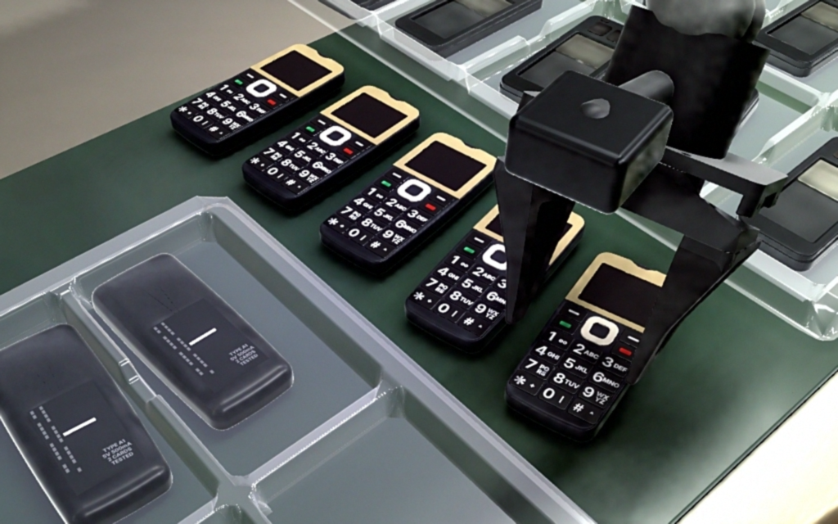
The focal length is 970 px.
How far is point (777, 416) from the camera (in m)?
0.441
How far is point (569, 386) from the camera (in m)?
0.434
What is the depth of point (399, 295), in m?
0.492
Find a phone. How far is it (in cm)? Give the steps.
Location: (246, 368)
Endpoints: (156, 374), (227, 303)
Size in the image = √((227 - 156)² + (374 - 303)²) = 100 px
Real size ≈ 4.8 cm
Distance = focal length · real size / size in the image = 970 · 4.8 / 100 = 46.6 cm
